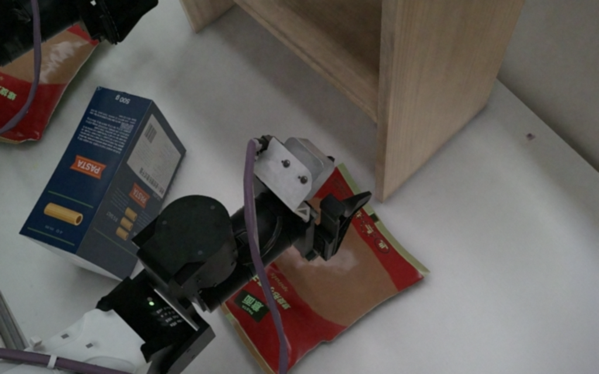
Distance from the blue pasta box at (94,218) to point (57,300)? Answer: 18.7 cm
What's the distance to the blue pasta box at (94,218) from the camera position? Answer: 62.9 cm
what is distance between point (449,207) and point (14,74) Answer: 62.7 cm
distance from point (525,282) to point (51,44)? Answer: 71.7 cm
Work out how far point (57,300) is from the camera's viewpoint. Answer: 74.9 cm
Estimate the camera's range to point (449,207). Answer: 74.1 cm
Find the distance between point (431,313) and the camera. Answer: 69.4 cm
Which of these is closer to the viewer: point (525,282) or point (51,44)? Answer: point (525,282)
